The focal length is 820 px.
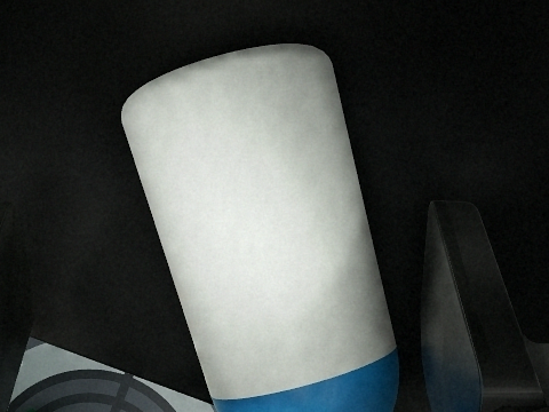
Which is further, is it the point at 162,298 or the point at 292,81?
the point at 162,298

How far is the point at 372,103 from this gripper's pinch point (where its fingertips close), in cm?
3.7

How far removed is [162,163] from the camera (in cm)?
11.4

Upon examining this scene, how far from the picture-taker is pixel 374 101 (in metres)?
0.14

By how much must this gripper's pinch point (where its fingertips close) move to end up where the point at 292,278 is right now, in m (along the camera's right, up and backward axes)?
(0.010, -0.005, 0.017)

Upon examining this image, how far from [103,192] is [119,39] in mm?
27

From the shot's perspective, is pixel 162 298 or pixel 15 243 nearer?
pixel 15 243

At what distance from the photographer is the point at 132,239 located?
0.14m

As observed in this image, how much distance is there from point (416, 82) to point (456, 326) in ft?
0.19

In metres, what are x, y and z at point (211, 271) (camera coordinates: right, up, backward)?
(-0.009, -0.009, -0.113)

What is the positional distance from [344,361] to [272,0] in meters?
0.07

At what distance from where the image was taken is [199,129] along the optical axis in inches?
4.36

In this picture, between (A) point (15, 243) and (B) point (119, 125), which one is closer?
(A) point (15, 243)

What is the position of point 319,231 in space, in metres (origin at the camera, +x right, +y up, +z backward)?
(0.006, -0.004, -0.112)

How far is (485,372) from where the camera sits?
0.292 ft

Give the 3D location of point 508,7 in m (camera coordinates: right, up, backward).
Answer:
(0.041, 0.035, -0.145)

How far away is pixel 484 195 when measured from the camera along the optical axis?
0.466 feet

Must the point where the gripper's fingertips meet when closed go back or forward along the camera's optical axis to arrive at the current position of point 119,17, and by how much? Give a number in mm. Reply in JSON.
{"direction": "forward", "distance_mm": 18}

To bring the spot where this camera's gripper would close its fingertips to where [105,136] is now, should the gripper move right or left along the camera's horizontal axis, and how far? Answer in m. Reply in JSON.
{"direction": "left", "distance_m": 0.022}

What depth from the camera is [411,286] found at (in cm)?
14.1

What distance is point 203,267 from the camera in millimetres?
113

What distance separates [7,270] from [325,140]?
0.05 meters

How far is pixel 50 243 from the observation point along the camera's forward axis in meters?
0.14

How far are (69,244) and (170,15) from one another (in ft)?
0.14
